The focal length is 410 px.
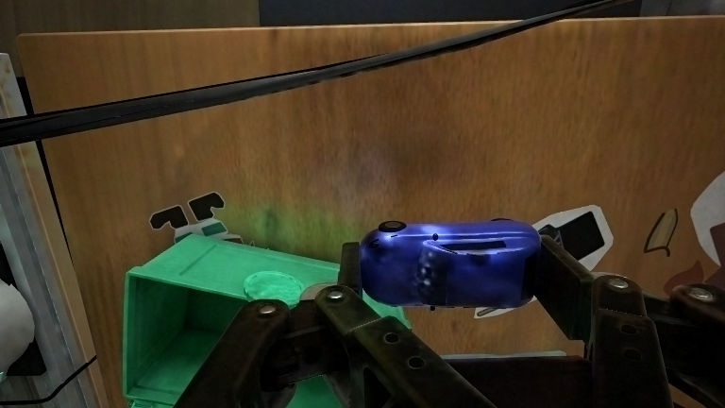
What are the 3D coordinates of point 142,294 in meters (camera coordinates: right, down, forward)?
(-0.111, 0.045, 0.207)

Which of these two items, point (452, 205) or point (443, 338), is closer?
point (452, 205)

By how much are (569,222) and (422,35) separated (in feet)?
0.452

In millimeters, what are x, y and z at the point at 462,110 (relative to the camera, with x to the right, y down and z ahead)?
(55, -52, 226)

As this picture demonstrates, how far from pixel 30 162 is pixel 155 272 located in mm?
401

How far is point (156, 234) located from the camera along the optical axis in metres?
0.255

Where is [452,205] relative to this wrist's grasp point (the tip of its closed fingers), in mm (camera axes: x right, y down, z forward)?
(21, -19, 75)

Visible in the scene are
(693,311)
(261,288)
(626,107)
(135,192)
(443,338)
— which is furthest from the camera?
(443,338)

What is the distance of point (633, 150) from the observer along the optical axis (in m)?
0.229

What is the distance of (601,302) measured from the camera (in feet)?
0.347

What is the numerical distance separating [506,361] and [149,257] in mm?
238

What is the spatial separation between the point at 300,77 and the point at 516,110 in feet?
0.691

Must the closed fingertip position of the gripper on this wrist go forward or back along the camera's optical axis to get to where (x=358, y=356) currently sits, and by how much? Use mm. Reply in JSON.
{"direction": "back", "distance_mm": 75}

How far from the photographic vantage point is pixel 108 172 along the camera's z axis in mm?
244

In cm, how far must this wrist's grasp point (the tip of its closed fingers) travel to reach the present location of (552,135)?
11.1

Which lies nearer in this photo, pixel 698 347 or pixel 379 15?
pixel 698 347

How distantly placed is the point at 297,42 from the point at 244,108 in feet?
0.154

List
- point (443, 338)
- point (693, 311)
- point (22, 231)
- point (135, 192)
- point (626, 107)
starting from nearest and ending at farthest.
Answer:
point (693, 311)
point (626, 107)
point (135, 192)
point (443, 338)
point (22, 231)

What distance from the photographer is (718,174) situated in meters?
0.232

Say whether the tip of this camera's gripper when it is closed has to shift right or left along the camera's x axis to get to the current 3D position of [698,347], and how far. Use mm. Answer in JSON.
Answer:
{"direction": "right", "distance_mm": 54}

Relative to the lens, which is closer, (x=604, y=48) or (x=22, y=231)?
(x=604, y=48)

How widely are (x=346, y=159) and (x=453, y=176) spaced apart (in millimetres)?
62

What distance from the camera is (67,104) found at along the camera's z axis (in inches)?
9.14

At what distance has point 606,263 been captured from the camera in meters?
0.251

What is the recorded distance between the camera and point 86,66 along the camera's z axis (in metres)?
0.225

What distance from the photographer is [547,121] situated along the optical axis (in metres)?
0.226

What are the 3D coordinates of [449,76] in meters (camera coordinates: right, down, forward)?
(0.047, -0.069, 0.220)
